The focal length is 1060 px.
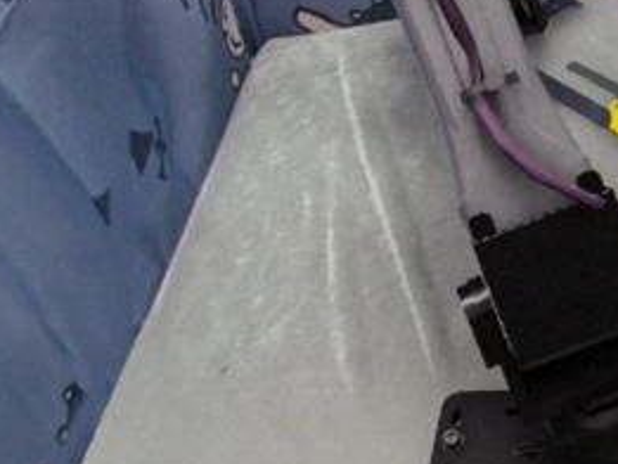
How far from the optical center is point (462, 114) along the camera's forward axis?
457mm

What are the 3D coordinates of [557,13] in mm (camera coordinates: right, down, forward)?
(217, -191, 903)

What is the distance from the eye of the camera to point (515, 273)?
45.4 cm

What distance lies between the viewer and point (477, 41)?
45.2 cm

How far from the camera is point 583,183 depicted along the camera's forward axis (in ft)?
1.471

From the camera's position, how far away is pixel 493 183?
0.456m

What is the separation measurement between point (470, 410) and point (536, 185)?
17.4 centimetres

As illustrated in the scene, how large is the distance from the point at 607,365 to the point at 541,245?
0.072 m

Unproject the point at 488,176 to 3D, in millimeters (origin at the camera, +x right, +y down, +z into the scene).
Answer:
(79, -24, 456)

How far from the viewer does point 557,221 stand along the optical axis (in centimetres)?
45.0

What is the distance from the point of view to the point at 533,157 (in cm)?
45.3

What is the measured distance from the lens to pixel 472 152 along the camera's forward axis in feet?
1.503

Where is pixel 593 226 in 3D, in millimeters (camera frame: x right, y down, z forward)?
(123, -2, 449)

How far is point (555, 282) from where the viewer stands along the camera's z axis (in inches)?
17.80

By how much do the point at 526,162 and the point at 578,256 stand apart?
48mm
